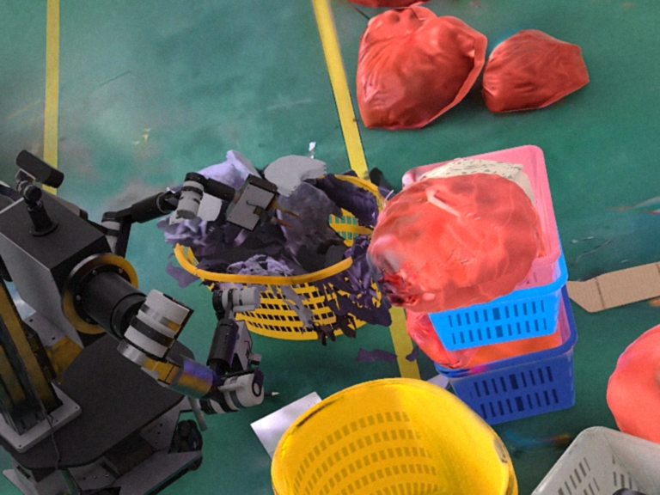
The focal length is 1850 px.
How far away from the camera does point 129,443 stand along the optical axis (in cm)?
478.7

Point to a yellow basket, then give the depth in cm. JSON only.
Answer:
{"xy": [345, 264], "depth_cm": 493.8}

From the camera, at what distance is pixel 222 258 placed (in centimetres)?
521.2

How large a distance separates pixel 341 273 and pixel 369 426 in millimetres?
573

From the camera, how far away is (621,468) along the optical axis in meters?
4.380

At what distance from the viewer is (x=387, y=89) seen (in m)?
5.874

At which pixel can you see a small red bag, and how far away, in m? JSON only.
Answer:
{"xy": [510, 74], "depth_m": 5.772}

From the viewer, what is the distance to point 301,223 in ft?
17.070

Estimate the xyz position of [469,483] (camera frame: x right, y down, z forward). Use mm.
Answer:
(334, 564, 4427)

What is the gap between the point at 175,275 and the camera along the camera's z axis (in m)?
5.177

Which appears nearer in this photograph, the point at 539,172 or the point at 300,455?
the point at 300,455

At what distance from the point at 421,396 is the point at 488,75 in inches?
65.67

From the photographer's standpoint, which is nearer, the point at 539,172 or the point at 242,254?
the point at 539,172

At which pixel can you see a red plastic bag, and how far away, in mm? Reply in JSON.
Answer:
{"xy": [455, 264], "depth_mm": 4345}

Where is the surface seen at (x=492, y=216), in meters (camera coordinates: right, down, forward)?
(0.385, -0.074, 4.377)

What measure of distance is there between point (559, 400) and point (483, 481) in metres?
0.434

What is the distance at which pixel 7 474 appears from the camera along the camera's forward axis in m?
4.876

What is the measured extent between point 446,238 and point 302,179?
96.0cm

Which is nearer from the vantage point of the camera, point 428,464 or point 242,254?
point 428,464

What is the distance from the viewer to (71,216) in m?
4.542
